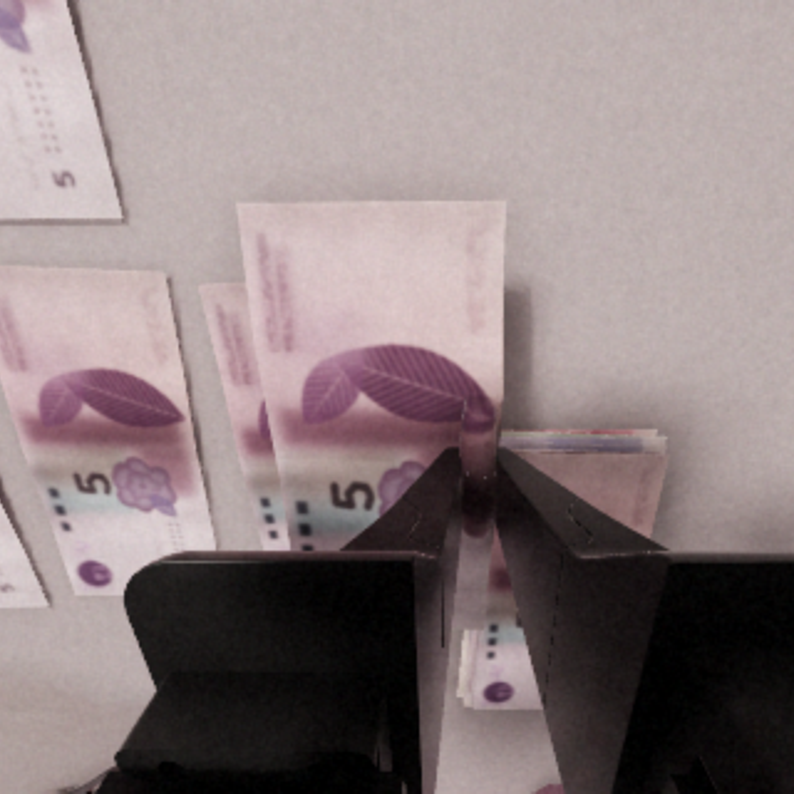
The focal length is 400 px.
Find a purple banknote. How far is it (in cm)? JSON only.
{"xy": [68, 351], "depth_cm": 13.6}
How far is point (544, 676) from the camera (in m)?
0.071
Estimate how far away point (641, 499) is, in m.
0.149
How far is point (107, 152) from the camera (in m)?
0.118
